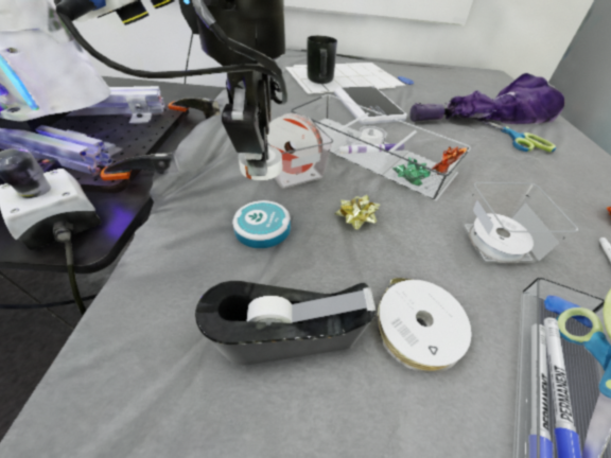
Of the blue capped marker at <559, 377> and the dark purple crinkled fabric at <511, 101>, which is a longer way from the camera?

The dark purple crinkled fabric

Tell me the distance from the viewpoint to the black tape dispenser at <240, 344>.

0.25 m

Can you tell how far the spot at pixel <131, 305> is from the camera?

0.35 m

